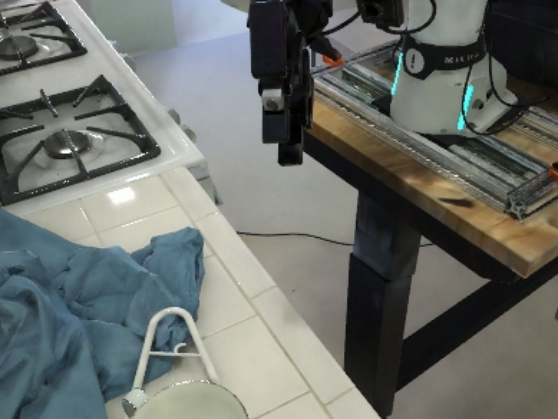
What's the camera depth reading for the point at column 324, row 207? The camera is 225.6 cm from the point at column 324, row 207.
Tell me the distance from the viewpoint to the point at column 362, row 78. Approximately 108.4 cm.
What's the depth of the white clothing hanger at column 190, row 320 in this frame? About 61.6 cm.
What's the distance to the point at column 438, row 139 from the camera position? Estimated at 91.1 cm.
